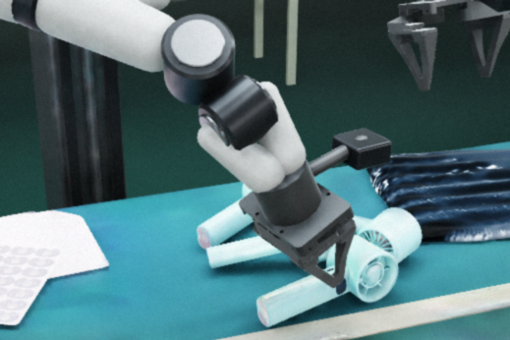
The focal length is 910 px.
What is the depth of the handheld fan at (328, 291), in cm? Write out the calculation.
Real span ~ 12.2 cm
Edge pixels: (286, 319), (388, 253)
Span in the image = sqrt((388 - 286)**2 + (319 - 253)**2) = 121 px
Distance from the camera = focal length * real span / span in the image = 910 * 12.2 / 121 = 91.8 cm
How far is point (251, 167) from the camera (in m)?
0.80
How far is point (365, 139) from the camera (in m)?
0.86
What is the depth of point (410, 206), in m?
1.08
